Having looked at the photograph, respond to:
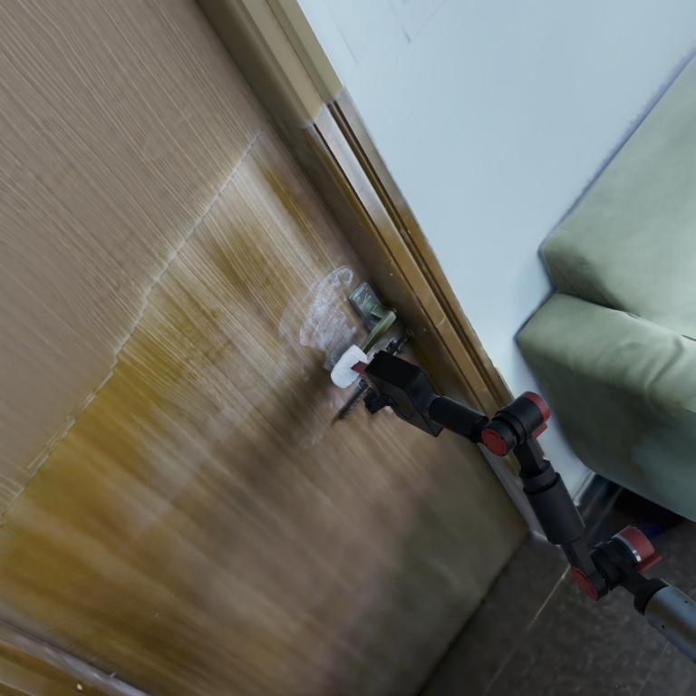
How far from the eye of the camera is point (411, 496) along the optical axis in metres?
1.830

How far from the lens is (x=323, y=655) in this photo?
1.800 metres

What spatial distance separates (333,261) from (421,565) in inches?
32.66

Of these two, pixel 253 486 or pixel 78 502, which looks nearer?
pixel 78 502

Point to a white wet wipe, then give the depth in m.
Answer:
(352, 357), 1.433 m

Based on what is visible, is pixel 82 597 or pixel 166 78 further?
pixel 82 597

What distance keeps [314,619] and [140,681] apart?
400 millimetres

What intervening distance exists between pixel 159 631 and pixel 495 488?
3.005ft

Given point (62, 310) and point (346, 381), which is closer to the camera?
point (62, 310)

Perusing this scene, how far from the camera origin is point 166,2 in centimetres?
109.2

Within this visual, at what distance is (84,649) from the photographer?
53.12 inches

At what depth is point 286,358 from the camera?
56.83 inches

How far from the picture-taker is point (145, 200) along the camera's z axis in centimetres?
116.5

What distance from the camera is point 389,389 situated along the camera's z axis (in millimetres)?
1327

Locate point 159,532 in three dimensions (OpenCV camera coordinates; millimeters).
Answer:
(-300, 293, 1376)

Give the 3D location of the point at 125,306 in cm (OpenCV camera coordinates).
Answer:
(-30.8, -5.7, 119.7)

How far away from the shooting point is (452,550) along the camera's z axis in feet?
6.622

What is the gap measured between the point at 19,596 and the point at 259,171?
70.3 cm
